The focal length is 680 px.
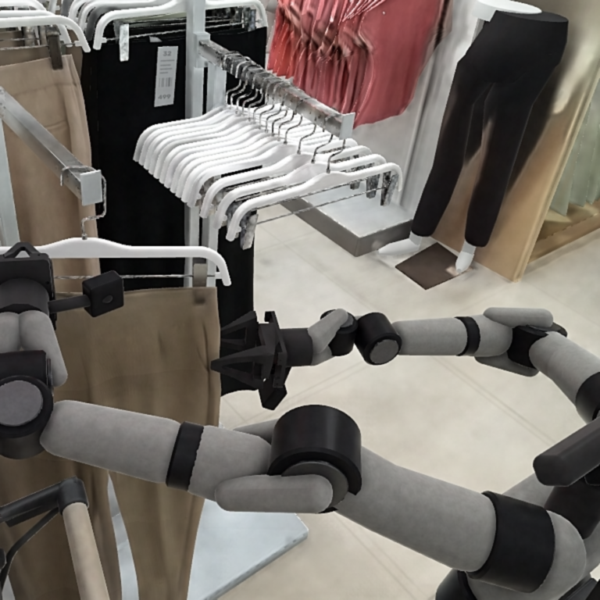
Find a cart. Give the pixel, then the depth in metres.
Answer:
(81, 540), 0.752 metres

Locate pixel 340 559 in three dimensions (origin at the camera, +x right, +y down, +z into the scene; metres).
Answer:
(0.111, 0.715, 1.875)

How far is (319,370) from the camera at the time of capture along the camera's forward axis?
2481 mm

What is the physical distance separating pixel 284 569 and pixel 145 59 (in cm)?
132.8

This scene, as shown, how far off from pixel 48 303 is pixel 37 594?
2.328 feet

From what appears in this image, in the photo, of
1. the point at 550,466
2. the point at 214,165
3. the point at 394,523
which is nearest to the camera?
the point at 394,523

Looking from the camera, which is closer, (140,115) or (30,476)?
(30,476)

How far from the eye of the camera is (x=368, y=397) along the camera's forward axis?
7.880ft

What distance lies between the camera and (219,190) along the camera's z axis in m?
1.028

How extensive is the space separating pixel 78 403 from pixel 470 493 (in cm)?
39.5

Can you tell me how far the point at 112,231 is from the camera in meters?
1.335

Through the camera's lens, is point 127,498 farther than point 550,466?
Yes

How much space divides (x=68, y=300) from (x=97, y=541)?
556 mm

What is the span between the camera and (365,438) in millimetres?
2244

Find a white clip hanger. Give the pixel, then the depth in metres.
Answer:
[198,259], 0.890 metres

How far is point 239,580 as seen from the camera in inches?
69.71

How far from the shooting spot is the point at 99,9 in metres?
1.160

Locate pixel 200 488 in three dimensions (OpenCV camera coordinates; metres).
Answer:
(-0.093, 0.176, 0.637)

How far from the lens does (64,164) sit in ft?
2.556
